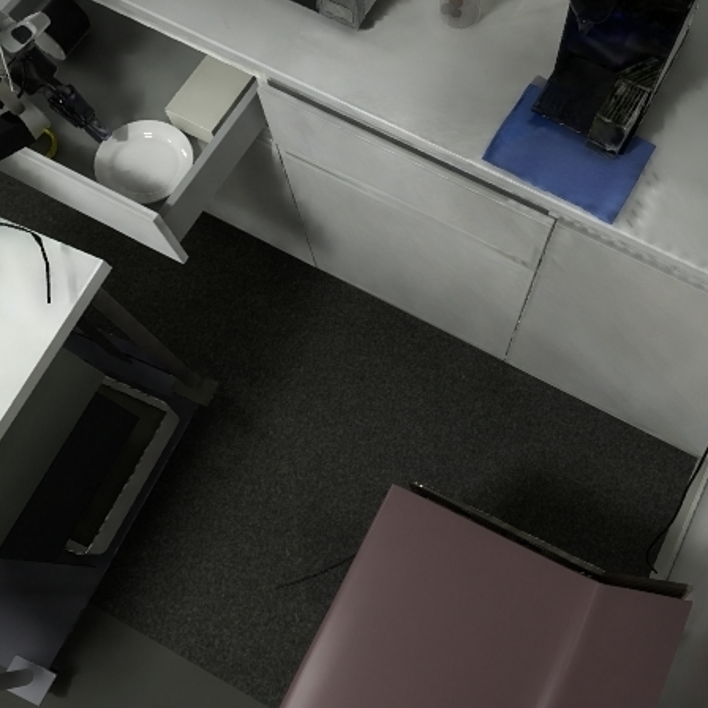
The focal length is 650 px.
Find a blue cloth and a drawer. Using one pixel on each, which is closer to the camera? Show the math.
Blue cloth: pixel (602, 193), depth ≈ 106.7 cm
Drawer: pixel (372, 169), depth ≈ 124.7 cm
Comparison: 106.7 < 124.7
Closer to the camera: blue cloth
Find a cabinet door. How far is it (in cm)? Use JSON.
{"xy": [610, 335], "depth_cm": 138.8}
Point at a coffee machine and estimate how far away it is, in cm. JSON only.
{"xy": [596, 86], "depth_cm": 112.5}
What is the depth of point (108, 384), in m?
1.718
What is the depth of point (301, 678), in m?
1.173
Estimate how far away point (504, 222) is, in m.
1.185
